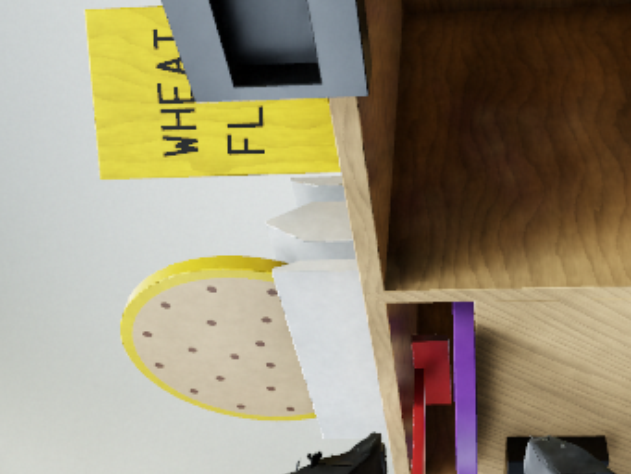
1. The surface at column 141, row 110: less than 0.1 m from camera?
Nope.
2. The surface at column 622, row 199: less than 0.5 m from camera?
Yep.
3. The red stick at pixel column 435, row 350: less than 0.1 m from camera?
Nope.
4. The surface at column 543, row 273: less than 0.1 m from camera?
Nope.
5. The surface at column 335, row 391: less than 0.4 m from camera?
Yep.
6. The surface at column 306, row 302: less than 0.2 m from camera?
Nope.
